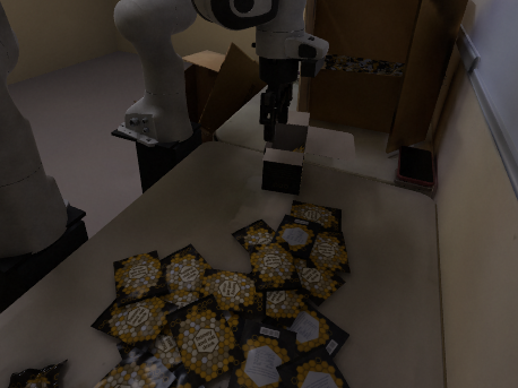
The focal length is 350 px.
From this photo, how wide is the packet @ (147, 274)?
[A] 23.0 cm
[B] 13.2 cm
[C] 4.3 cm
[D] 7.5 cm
[D] 7.5 cm
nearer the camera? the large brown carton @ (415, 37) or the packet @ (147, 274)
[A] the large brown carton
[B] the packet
[B] the packet
